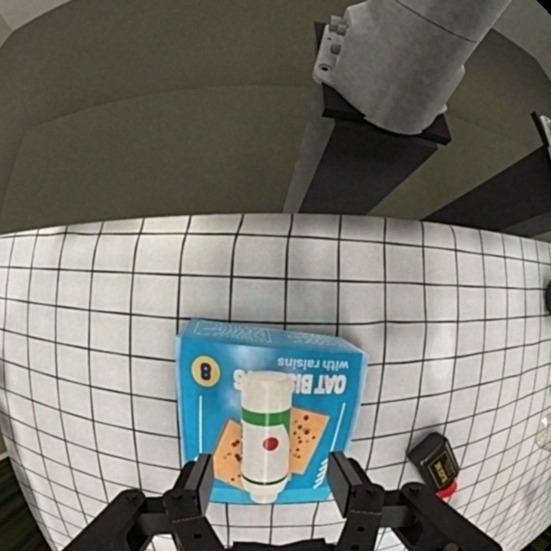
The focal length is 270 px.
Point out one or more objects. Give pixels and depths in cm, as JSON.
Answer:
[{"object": "black bottle", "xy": [430, 457], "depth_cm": 19.5}, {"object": "white bottle", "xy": [261, 445], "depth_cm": 14.5}]

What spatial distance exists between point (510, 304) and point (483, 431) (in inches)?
6.48

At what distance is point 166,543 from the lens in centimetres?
18.6

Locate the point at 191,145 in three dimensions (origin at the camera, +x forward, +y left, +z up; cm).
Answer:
(100.2, 34.2, 54.0)

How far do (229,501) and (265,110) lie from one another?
127.0 centimetres

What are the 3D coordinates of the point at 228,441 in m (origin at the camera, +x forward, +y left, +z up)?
(0.171, 0.033, -0.122)

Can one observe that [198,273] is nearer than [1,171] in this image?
Yes

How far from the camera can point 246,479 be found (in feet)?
0.48

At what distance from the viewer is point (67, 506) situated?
0.584 ft

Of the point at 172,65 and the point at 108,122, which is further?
the point at 172,65

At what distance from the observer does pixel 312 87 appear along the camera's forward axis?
109.5 cm

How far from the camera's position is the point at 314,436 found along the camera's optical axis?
0.18 metres

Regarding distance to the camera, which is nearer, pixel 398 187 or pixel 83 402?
pixel 83 402

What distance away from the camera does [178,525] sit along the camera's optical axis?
0.188 ft

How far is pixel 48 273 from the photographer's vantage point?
8.60 inches

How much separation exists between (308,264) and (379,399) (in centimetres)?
14.7

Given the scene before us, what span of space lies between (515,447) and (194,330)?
1.557 ft

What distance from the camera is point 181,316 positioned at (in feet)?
0.74
